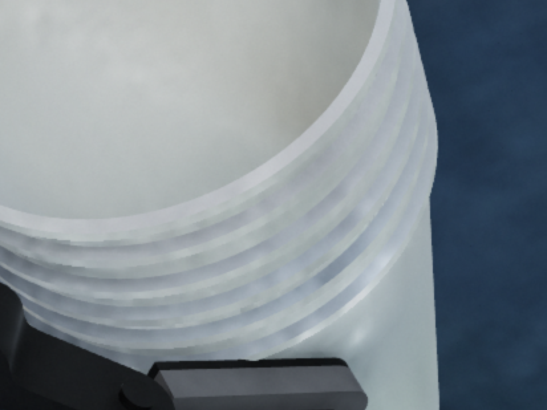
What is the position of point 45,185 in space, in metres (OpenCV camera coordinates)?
(-0.037, -0.003, 0.296)

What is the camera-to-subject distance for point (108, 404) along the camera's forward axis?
0.785ft

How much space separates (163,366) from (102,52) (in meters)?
0.068

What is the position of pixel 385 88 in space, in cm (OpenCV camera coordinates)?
(1.5, -1.6, 24.5)

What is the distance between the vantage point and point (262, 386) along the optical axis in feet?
0.850

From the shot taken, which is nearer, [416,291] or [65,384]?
[65,384]

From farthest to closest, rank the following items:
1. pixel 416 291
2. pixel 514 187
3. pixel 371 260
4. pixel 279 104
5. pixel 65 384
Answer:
pixel 514 187 > pixel 279 104 > pixel 416 291 > pixel 371 260 > pixel 65 384

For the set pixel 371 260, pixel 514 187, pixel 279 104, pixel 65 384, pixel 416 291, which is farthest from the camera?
pixel 514 187

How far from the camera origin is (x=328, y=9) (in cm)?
28.5

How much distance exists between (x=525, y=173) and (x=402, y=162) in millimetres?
171

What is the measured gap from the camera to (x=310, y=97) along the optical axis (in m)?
0.307

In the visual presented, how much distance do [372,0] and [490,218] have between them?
0.161 meters

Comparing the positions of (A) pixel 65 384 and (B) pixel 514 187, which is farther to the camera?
(B) pixel 514 187

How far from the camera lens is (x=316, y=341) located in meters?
0.269

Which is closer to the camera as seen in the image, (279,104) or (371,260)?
(371,260)

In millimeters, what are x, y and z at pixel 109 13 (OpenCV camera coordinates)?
(-26, -31, 295)

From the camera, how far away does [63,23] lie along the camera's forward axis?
291mm

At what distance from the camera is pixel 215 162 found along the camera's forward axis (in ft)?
1.064

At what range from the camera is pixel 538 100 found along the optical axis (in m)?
0.434

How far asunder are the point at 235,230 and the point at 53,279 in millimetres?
29

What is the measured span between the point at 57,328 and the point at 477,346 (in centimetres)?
15.7

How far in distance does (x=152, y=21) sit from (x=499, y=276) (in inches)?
5.45

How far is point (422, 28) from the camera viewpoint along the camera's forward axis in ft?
1.488
